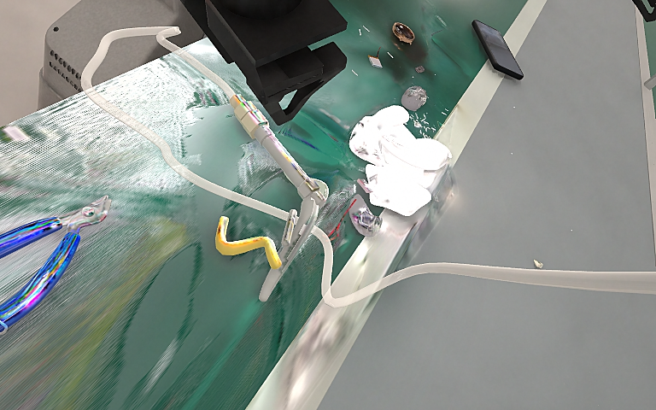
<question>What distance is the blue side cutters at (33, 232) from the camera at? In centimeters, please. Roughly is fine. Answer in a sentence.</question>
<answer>The estimated depth of the blue side cutters at (33, 232) from the camera is 34 centimeters.</answer>
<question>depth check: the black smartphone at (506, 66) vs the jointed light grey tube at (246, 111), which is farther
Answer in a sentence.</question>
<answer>When the black smartphone at (506, 66) and the jointed light grey tube at (246, 111) are compared by camera distance, the farther is the black smartphone.</answer>
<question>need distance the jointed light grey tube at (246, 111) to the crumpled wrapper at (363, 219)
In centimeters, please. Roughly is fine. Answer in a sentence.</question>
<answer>The jointed light grey tube at (246, 111) and the crumpled wrapper at (363, 219) sit about 17 centimeters from each other.</answer>
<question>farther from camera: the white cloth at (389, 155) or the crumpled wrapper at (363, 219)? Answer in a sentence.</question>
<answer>Of the white cloth at (389, 155) and the crumpled wrapper at (363, 219), the more distant from the viewpoint is the white cloth.</answer>
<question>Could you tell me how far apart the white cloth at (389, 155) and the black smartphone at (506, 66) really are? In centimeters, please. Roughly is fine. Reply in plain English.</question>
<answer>Straight-line distance, the white cloth at (389, 155) to the black smartphone at (506, 66): 48 centimeters.</answer>
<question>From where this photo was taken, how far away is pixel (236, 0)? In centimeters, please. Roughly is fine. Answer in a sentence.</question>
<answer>The photo places pixel (236, 0) at a depth of 27 centimeters.</answer>
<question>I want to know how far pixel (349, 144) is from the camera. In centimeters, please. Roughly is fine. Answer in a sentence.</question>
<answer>Pixel (349, 144) appears at a camera distance of 59 centimeters.</answer>
